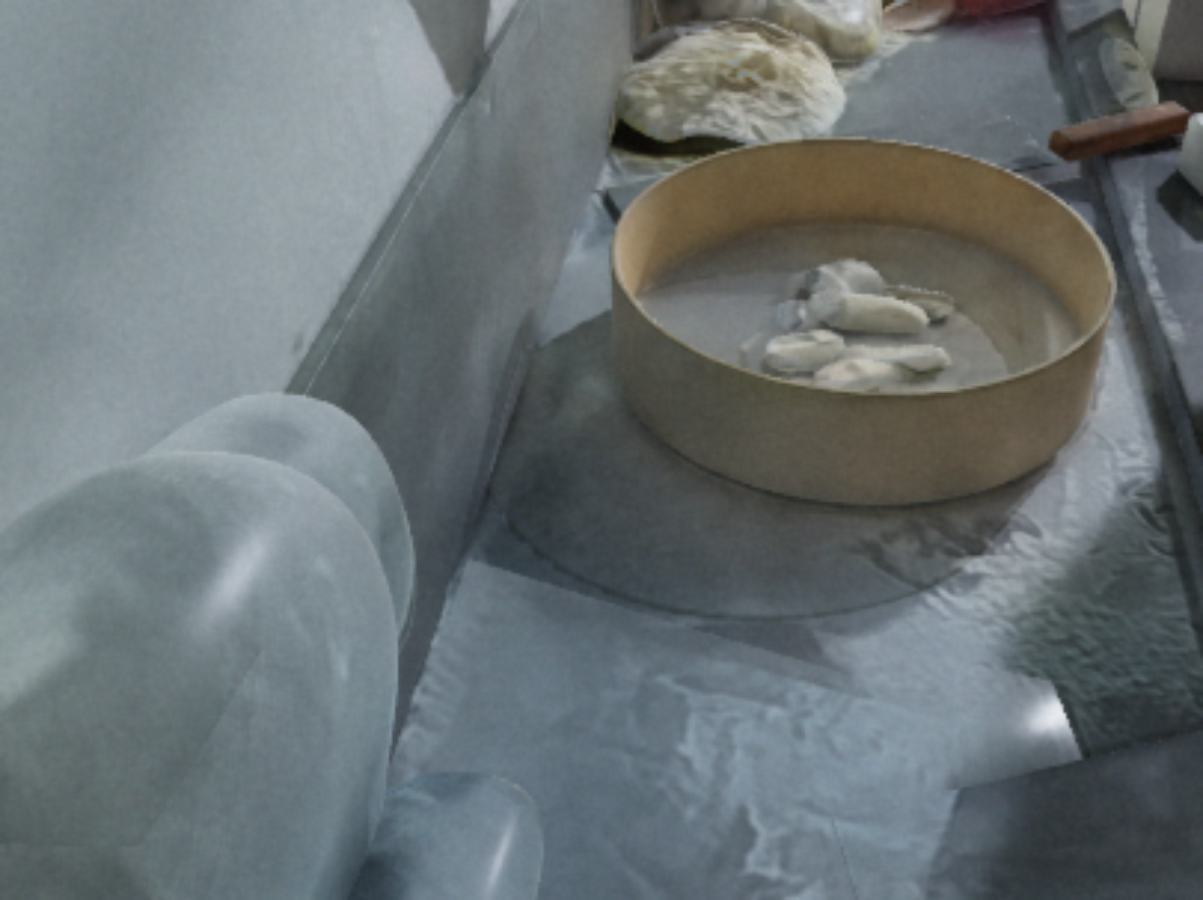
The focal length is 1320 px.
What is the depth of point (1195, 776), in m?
0.555
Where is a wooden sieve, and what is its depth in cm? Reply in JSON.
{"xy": [684, 230], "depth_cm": 89.2}
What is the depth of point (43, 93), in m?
0.300
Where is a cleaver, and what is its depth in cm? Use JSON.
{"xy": [1079, 880], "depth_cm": 52.3}
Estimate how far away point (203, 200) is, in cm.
38.4
